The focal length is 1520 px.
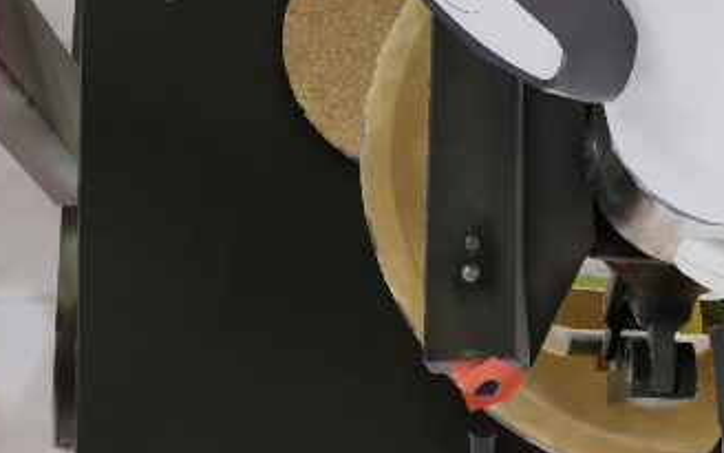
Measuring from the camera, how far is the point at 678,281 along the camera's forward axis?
1.862 ft

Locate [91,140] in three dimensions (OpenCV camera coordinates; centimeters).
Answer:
(-15.5, -4.9, 88.6)

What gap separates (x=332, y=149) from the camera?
2.831 feet

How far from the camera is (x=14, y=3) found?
130.7cm

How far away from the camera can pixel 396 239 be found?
67.6cm

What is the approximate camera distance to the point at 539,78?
1.536ft

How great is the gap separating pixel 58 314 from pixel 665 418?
925 millimetres

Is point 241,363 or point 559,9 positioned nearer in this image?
point 559,9

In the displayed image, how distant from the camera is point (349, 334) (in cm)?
82.3

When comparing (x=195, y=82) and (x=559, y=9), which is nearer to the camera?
(x=559, y=9)

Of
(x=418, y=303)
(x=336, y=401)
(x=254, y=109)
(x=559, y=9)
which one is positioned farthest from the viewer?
(x=254, y=109)

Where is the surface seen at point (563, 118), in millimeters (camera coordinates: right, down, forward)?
(74, -40, 554)

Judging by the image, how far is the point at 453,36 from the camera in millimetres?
567

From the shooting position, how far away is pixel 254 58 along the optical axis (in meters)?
0.890

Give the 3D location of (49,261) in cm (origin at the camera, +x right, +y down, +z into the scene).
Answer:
(-33.9, 3.9, 168.3)

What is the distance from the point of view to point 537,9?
0.434 meters

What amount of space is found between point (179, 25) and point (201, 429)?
0.800 ft

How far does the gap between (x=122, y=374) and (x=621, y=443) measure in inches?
12.36

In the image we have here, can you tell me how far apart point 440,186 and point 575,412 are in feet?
0.565

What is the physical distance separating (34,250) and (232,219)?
2.894 feet

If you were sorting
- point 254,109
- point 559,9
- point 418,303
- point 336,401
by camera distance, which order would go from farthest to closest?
point 254,109
point 336,401
point 418,303
point 559,9

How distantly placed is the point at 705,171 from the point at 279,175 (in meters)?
0.423
